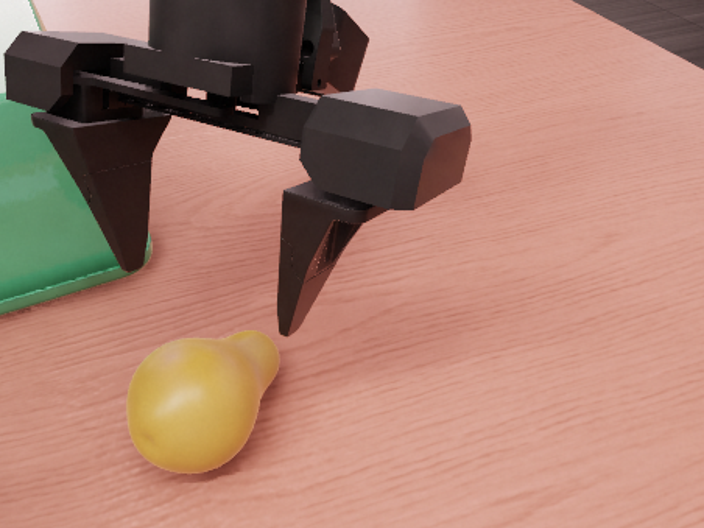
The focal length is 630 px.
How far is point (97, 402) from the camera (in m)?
0.35
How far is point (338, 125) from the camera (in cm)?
19.5
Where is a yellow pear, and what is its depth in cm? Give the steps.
Position in the image: (217, 385)
Edge pixels: (164, 468), (219, 339)
Apparent span = √((219 − 164)² + (468 − 339)²) = 140 px
Real span ≈ 6.4 cm
Depth = focal length × real span ÷ apparent span = 630 × 6.4 ÷ 140 = 28.8 cm
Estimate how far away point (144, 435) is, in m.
0.28
